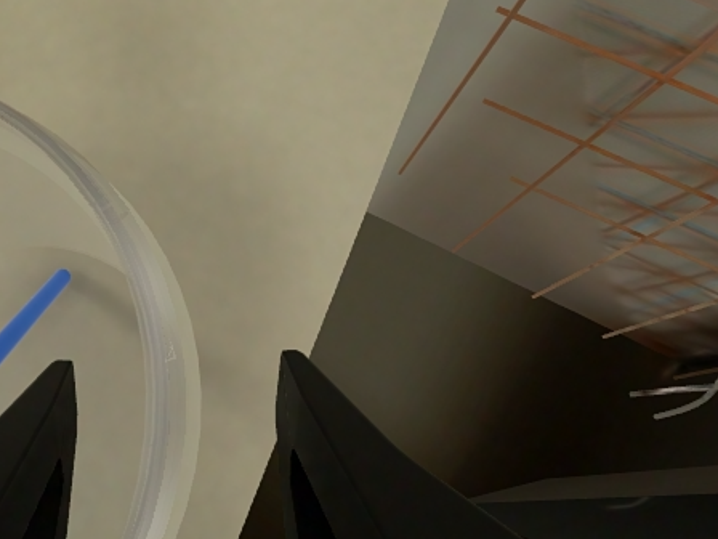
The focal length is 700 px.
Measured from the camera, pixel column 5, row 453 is 2.9 inches away.
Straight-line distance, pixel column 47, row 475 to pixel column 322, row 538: 1.5 inches.
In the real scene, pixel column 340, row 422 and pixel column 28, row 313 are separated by 6.9 inches, point to point.
